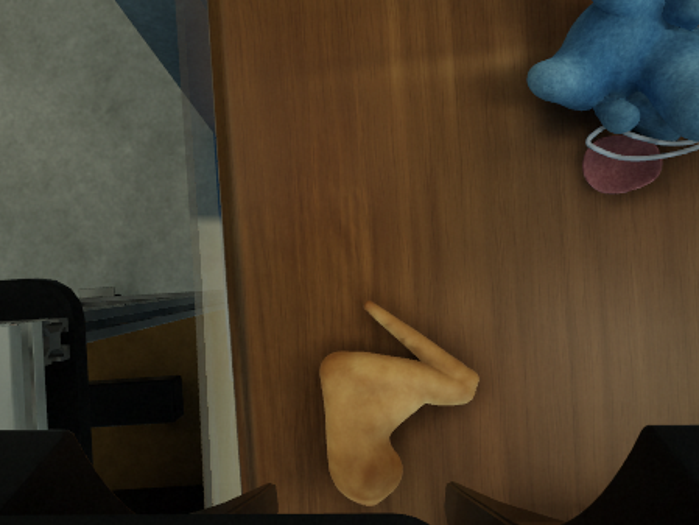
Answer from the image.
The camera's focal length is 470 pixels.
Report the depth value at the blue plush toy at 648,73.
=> About 157 millimeters
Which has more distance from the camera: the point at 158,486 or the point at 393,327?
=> The point at 158,486
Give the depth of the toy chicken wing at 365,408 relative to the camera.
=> About 164 millimeters
